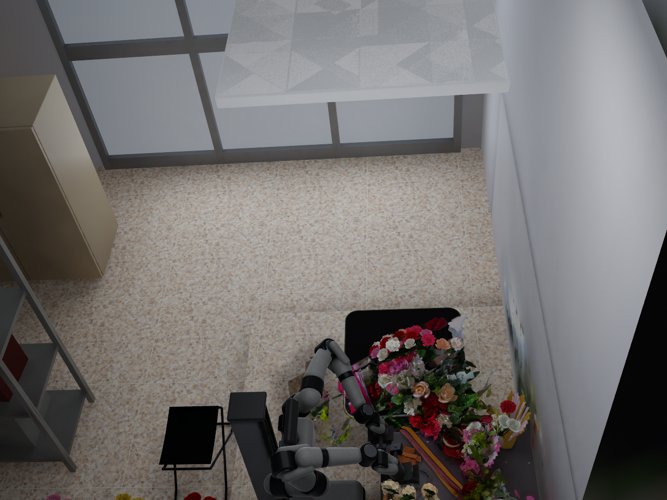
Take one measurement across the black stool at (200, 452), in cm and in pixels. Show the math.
Actual size ≈ 31.3 cm
Edge pixels: (162, 449), (225, 455)
Size in the image = √((225 - 162)² + (455 - 449)²) = 63 px
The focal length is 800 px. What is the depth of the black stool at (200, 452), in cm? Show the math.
Distance = focal length · actual size / size in the image = 800 · 31.3 / 63 = 397.5 cm
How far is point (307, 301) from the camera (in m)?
4.597
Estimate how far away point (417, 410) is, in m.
3.348
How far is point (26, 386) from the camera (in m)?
3.726
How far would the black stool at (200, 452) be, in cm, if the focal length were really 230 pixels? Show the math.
Distance = focal length · actual size / size in the image = 230 · 31.3 / 63 = 114.3 cm
